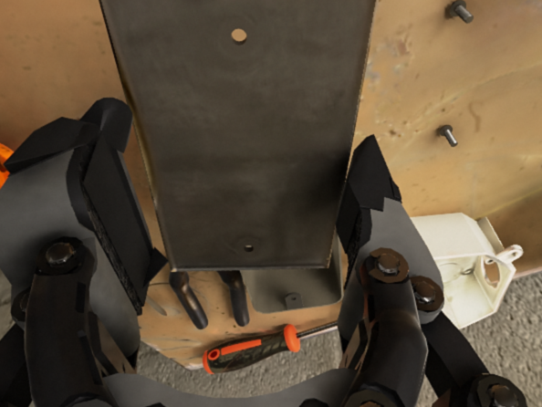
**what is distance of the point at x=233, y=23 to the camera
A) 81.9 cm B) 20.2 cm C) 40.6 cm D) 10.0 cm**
D

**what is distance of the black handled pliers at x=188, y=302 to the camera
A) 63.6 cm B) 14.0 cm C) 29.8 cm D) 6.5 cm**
C

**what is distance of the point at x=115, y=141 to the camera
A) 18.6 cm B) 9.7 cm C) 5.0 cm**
B

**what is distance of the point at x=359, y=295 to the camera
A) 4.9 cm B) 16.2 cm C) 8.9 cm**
C

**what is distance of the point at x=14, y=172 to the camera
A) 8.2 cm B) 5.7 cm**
A

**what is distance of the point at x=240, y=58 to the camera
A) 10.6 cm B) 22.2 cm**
A

